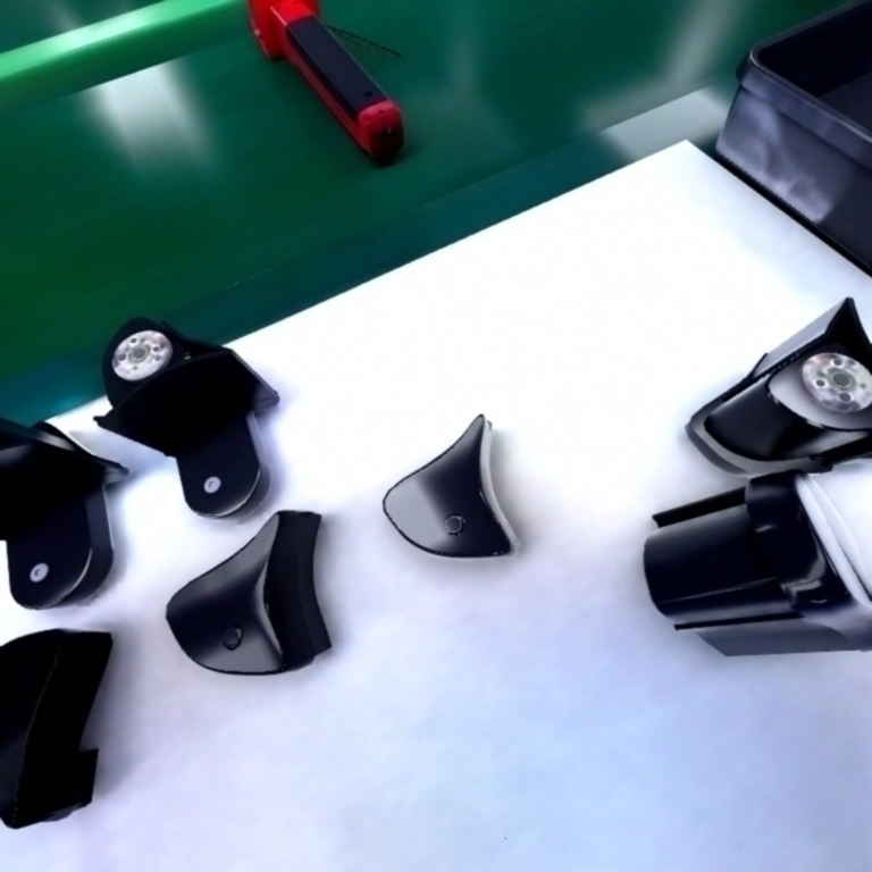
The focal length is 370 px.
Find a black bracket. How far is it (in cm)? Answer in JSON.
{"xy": [48, 520], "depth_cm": 19.1}
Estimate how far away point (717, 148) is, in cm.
27.4
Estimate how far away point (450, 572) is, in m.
0.19
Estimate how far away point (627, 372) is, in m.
0.22
